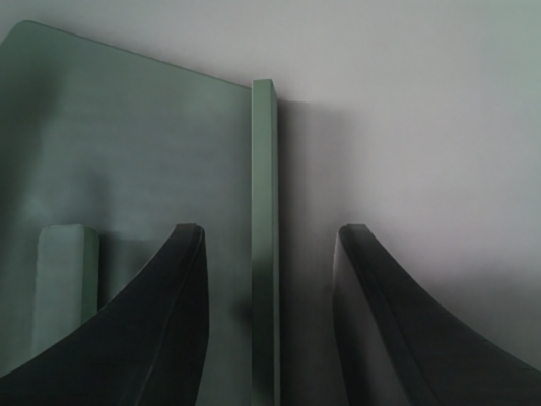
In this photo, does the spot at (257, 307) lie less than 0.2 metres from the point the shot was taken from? yes
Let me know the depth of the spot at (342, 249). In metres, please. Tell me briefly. In camera coordinates, the spot at (342, 249) has a depth of 0.111 metres.
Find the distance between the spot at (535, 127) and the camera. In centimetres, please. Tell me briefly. The camera is separated from the spot at (535, 127) by 14.0 centimetres.
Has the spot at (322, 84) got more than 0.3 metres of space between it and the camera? no
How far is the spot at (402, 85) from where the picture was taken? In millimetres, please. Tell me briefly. From the viewpoint of this photo, the spot at (402, 85) is 147 millimetres away.
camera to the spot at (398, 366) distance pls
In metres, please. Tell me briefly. The camera is separated from the spot at (398, 366) by 0.072 metres.
